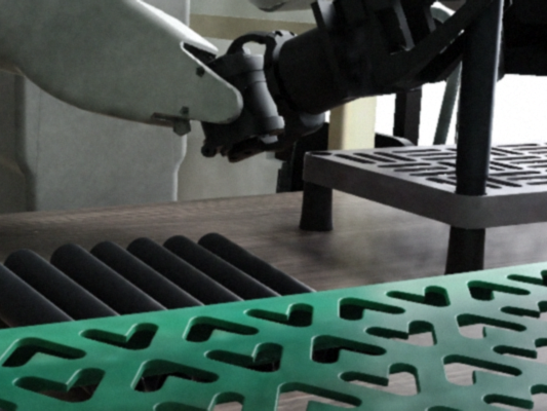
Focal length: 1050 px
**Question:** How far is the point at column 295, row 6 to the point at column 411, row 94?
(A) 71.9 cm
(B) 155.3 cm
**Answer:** A

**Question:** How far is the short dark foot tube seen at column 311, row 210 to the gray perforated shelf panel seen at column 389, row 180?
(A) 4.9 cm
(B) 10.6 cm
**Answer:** B

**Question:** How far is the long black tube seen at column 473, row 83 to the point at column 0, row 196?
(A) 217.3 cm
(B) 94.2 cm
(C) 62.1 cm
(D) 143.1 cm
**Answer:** C

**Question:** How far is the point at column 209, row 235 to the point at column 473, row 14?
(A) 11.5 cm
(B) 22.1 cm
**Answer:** B

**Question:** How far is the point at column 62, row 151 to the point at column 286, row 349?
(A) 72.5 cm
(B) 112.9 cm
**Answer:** A

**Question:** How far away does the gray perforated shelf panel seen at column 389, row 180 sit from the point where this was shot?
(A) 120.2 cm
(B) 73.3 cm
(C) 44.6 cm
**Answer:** B

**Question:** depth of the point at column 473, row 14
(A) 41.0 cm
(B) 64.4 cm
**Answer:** B

